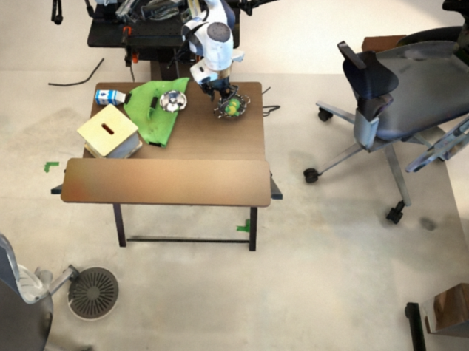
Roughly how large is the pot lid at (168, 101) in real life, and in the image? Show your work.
Real span ~ 9.7 cm
Edge pixels: (159, 101), (186, 101)
Apparent span = 186 - 159 = 27 px
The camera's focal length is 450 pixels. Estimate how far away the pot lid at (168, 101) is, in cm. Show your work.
Distance = focal length * real span / apparent span = 450 * 9.7 / 27 = 161.7 cm
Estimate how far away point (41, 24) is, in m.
2.957
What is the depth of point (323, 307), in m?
1.924
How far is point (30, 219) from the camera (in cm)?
223.2
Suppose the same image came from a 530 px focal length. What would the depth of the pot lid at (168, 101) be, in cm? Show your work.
Distance = focal length * real span / apparent span = 530 * 9.7 / 27 = 190.4 cm
